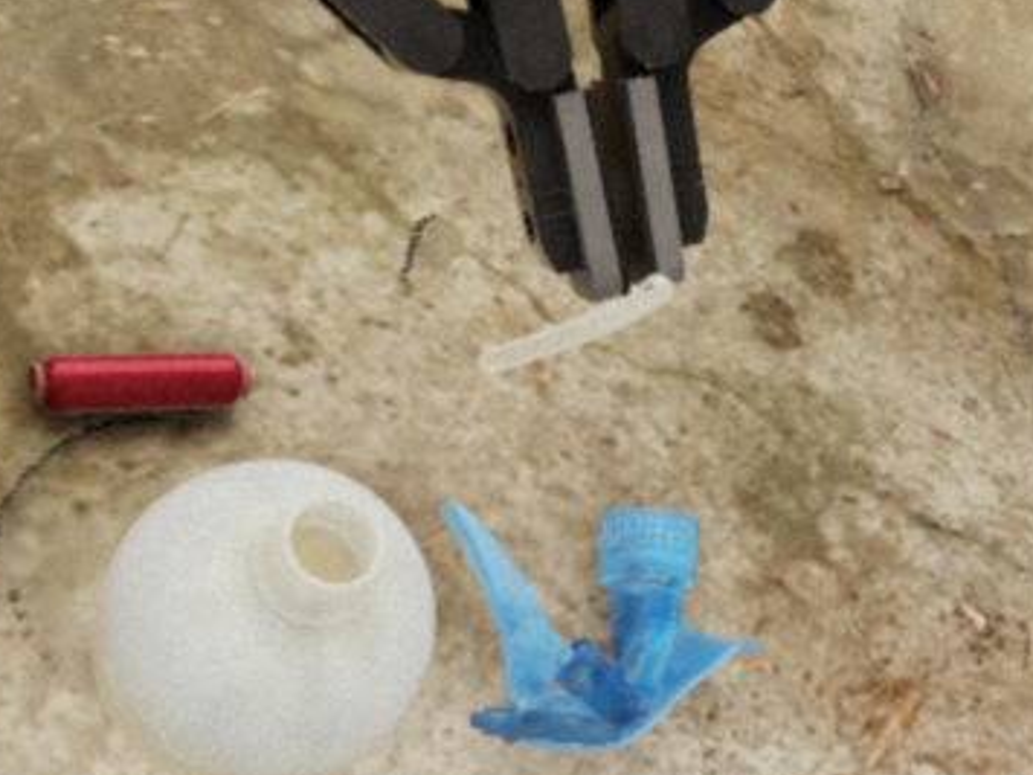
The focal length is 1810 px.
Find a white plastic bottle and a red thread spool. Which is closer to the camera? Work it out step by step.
White plastic bottle: at (271, 619), depth: about 41.2 cm
Red thread spool: at (178, 378), depth: about 48.7 cm
Depths: 41.2 < 48.7
Closer: white plastic bottle
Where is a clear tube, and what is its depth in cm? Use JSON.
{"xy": [515, 352], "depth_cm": 38.0}
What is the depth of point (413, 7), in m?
0.30
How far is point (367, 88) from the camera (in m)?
0.59
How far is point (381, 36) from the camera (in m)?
0.30
